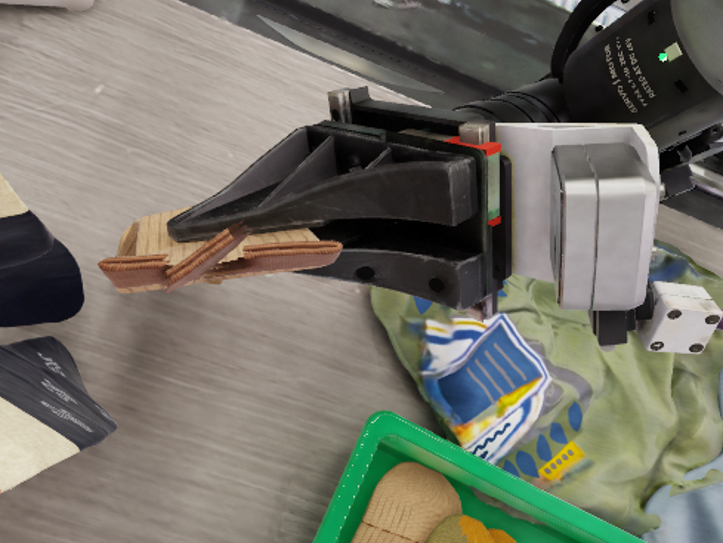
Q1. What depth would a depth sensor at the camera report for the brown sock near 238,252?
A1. 22.4 cm

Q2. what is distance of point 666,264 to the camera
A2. 54.1 cm

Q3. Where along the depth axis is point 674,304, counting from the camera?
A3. 19.9 cm

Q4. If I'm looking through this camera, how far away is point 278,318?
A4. 46.8 cm

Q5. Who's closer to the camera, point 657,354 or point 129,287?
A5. point 129,287

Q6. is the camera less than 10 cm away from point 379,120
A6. nope

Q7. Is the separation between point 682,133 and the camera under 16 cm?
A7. nope

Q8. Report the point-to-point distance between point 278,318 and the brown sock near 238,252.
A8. 24.8 cm

